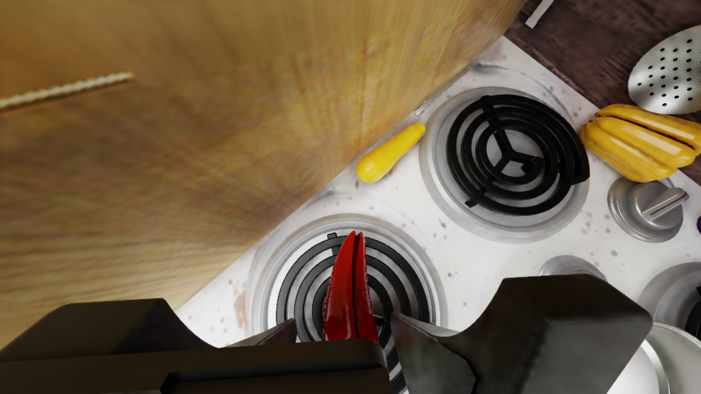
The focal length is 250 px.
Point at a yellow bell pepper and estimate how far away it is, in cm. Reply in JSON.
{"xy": [662, 145], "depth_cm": 16.8}
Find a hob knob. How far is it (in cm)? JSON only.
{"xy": [650, 210], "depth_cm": 18.4}
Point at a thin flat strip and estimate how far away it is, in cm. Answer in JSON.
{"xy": [430, 101], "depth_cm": 21.7}
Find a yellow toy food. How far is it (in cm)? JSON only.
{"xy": [386, 160], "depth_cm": 18.5}
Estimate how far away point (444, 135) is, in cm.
20.6
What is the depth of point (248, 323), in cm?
17.4
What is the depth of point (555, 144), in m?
0.194
